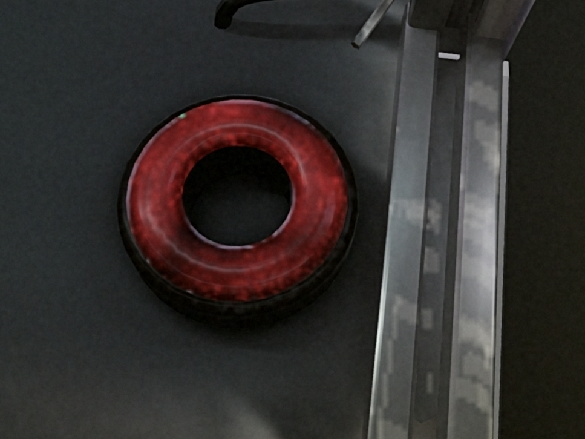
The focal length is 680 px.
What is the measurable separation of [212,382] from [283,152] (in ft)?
0.201

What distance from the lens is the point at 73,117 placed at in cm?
20.1

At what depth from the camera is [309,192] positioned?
0.561 feet

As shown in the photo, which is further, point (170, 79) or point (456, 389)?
point (170, 79)

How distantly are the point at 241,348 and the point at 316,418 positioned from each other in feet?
0.085

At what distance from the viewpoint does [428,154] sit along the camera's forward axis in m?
0.188

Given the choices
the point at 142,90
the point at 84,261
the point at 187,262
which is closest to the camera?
the point at 187,262

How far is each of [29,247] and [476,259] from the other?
0.390 ft

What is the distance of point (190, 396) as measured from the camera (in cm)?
17.1

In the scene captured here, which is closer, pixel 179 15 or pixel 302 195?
pixel 302 195

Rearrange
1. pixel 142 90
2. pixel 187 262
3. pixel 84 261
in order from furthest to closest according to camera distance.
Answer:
pixel 142 90 > pixel 84 261 > pixel 187 262

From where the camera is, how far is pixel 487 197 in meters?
0.183

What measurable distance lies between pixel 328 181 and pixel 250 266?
0.030 metres

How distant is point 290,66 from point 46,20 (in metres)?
0.078

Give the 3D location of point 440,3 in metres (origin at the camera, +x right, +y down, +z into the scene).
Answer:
(0.042, -0.061, 0.192)

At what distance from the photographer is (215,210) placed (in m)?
0.190

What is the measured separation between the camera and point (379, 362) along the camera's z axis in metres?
0.166

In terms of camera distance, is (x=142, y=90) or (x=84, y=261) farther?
(x=142, y=90)

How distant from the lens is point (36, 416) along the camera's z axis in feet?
0.552

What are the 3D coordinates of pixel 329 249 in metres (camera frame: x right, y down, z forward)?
(0.009, 0.007, 0.167)

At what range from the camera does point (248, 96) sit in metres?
0.184

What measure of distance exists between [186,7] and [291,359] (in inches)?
4.57

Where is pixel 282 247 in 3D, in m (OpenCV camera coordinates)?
(-0.002, 0.007, 0.165)
